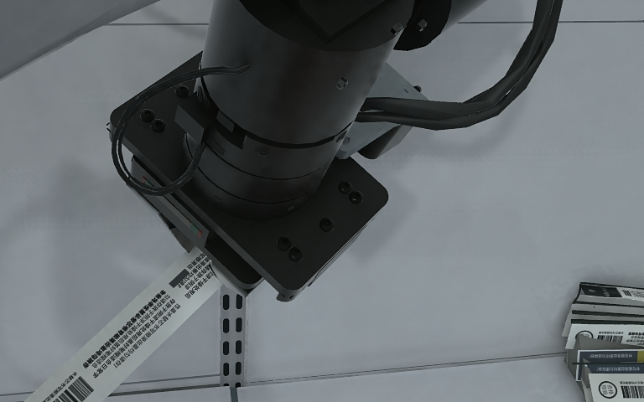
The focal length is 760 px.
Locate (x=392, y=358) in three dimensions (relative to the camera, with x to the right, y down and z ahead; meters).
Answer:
(0.055, 0.124, 0.597)

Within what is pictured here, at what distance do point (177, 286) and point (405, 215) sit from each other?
182 mm

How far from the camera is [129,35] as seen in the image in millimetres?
396

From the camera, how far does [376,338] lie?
1.898 feet

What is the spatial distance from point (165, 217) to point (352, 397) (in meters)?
0.305

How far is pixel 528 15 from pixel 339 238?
0.207 metres

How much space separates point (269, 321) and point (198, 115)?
31.4cm

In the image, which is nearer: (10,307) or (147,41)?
(147,41)

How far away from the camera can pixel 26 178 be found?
0.440 metres

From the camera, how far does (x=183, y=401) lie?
56.4cm

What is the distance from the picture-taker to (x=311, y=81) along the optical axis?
216mm

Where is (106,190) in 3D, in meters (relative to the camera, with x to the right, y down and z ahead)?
(-0.129, -0.006, 0.455)

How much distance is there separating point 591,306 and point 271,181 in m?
0.408

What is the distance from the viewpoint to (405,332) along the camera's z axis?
22.85 inches

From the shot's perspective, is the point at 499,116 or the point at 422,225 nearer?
the point at 499,116

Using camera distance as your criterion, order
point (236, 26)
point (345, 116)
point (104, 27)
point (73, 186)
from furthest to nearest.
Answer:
point (73, 186) → point (104, 27) → point (345, 116) → point (236, 26)

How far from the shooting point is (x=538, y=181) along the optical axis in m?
0.508

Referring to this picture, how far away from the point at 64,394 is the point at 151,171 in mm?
129

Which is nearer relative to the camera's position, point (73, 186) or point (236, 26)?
point (236, 26)

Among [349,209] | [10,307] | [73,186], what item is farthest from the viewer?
[10,307]

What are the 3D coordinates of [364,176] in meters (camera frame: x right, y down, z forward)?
(0.018, -0.010, 0.316)

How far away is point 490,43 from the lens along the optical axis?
0.434m

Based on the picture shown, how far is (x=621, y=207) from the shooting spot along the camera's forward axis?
53.8 cm
